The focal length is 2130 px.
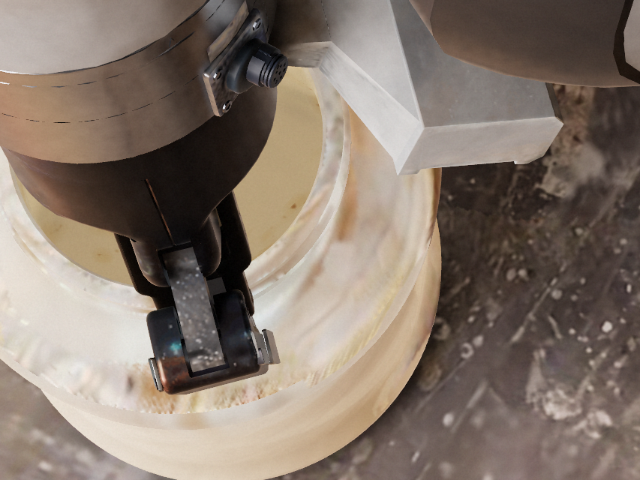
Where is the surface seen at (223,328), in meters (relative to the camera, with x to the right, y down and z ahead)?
(-0.026, 0.024, 0.567)

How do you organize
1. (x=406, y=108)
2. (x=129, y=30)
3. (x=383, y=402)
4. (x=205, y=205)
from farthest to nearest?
(x=383, y=402) > (x=205, y=205) > (x=406, y=108) > (x=129, y=30)

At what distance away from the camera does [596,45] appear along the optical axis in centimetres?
38.6

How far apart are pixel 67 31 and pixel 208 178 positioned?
0.10 m

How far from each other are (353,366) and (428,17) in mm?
369

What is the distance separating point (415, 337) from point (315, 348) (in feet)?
0.56

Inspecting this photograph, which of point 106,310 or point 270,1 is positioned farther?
point 106,310

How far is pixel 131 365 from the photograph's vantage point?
692 millimetres

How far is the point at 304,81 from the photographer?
879mm

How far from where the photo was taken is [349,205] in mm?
697

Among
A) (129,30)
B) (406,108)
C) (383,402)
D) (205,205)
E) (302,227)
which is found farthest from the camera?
(383,402)

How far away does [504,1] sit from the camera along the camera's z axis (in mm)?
381

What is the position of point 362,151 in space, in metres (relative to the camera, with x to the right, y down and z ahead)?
(0.014, -0.029, 0.701)

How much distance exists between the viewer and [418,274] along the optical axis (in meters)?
0.72

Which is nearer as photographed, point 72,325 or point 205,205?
point 205,205

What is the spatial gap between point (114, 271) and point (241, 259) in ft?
0.97

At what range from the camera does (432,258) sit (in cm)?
87.0

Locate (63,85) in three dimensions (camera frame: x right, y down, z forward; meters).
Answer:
(-0.056, -0.033, 0.461)

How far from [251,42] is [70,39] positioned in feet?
0.18

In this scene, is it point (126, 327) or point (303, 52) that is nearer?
point (303, 52)

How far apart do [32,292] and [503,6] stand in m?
0.34

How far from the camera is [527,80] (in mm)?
500

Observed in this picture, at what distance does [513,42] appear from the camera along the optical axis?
0.39 m
